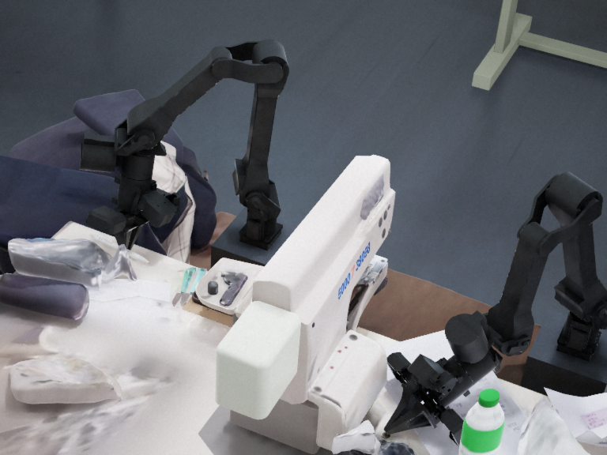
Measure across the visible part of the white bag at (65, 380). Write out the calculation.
Physical span ≈ 17.0 cm
Edges: (11, 382), (115, 379)
Apparent span = √((115 - 11)² + (382 - 379)²) = 104 px
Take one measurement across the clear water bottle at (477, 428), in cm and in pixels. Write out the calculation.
Physical span ≈ 5.7 cm
Edges: (463, 426), (502, 432)
Apparent span = √((502 - 463)² + (432 - 426)²) = 39 px
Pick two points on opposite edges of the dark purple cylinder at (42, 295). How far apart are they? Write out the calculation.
Physical span ≈ 6.1 cm
Edges: (40, 313), (46, 278)
Apparent span = √((46 - 40)² + (313 - 278)²) = 36 px
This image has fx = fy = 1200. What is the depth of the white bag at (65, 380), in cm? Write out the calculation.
Depth = focal length × physical span / apparent span = 1200 × 17.0 / 104 = 196.2 cm
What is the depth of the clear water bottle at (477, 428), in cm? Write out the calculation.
Depth = focal length × physical span / apparent span = 1200 × 5.7 / 39 = 175.4 cm
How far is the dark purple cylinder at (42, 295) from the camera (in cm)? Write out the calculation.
Depth = focal length × physical span / apparent span = 1200 × 6.1 / 36 = 203.3 cm
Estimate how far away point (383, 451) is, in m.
1.829
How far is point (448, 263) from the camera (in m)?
3.440
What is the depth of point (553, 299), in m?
3.343
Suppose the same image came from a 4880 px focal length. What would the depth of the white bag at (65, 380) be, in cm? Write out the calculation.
Depth = focal length × physical span / apparent span = 4880 × 17.0 / 104 = 797.7 cm
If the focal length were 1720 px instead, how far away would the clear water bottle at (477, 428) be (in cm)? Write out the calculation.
Depth = focal length × physical span / apparent span = 1720 × 5.7 / 39 = 251.4 cm
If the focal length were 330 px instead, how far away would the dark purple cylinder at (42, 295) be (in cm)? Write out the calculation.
Depth = focal length × physical span / apparent span = 330 × 6.1 / 36 = 55.9 cm
